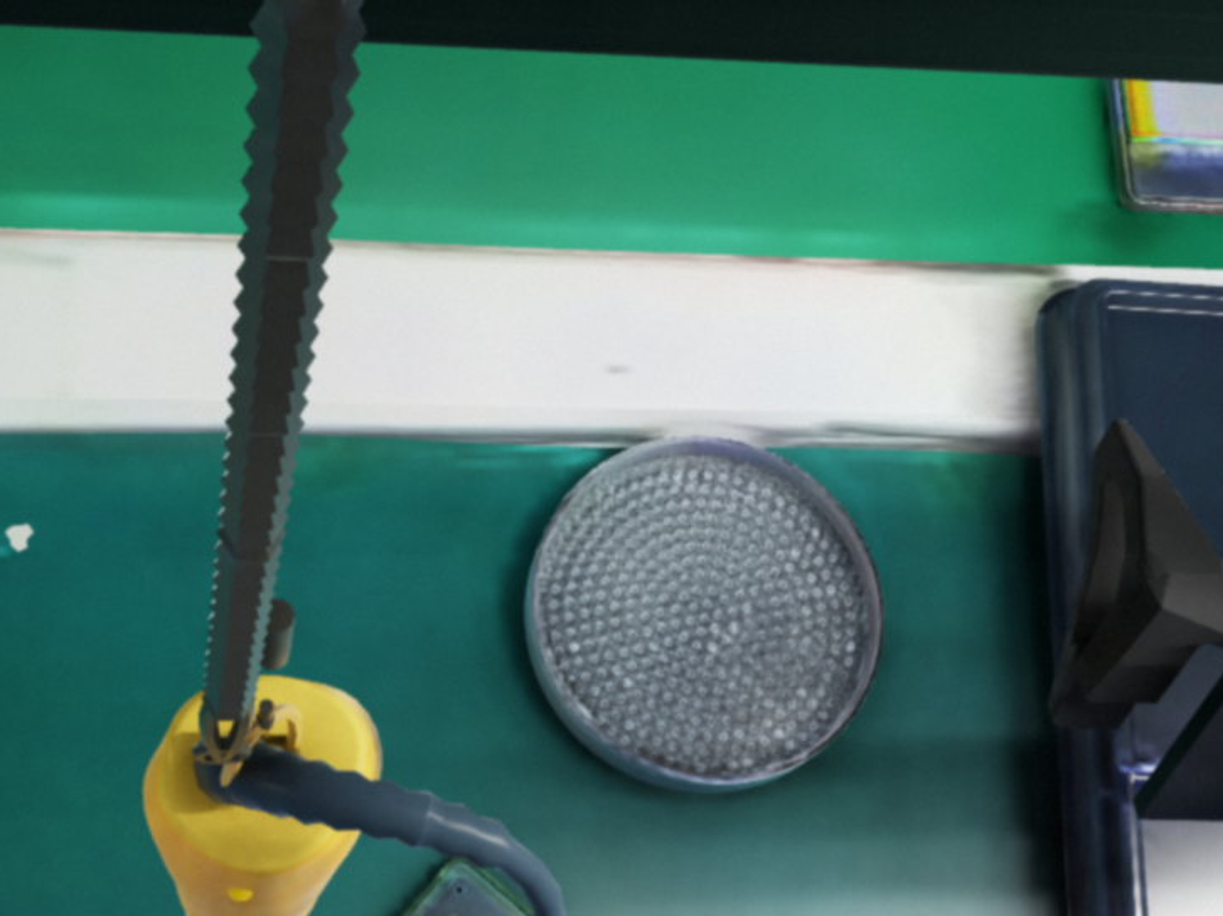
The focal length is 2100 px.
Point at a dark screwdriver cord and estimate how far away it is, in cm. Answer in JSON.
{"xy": [334, 795], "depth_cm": 34.4}
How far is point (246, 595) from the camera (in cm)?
25.5
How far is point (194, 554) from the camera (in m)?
0.682
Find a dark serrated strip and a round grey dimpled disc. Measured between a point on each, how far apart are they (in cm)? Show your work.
Dark serrated strip: at (287, 270), depth ≈ 17.2 cm
Round grey dimpled disc: at (637, 580), depth ≈ 69.6 cm
Offset in the image plane ≈ 4.0 cm
Depth offset = 69.6 − 17.2 = 52.4 cm
Total distance = √(offset in the image plane² + depth offset²) = √(4.0² + 52.4²) = 52.6 cm
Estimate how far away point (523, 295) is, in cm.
70.8
